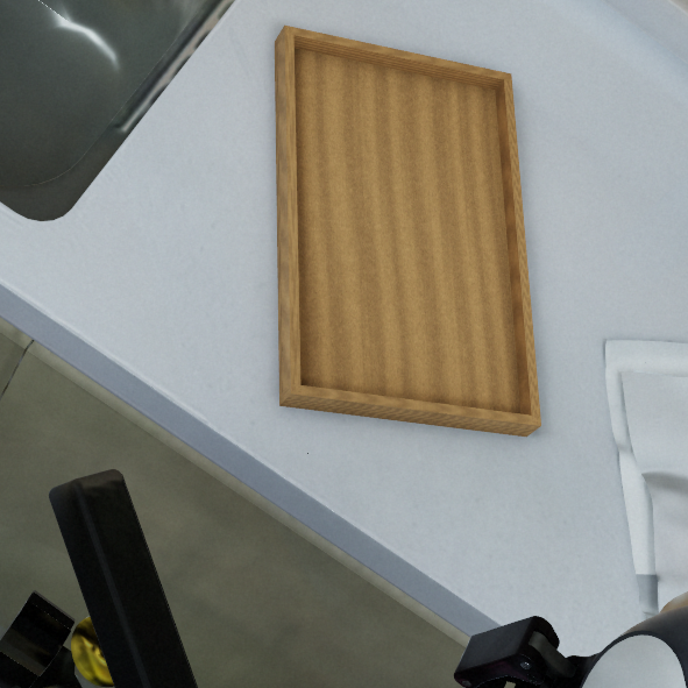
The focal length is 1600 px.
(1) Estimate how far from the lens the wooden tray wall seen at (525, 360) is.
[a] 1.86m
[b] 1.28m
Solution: [b] 1.28m
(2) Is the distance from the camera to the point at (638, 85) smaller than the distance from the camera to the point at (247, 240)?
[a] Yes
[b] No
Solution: [b] No
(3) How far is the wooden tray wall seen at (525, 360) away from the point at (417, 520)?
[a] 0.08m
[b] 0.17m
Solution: [b] 0.17m
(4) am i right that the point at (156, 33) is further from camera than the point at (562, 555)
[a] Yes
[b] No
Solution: [a] Yes
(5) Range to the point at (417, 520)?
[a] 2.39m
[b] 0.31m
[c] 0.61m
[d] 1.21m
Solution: [d] 1.21m
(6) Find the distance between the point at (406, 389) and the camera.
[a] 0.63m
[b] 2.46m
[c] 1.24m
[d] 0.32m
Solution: [c] 1.24m
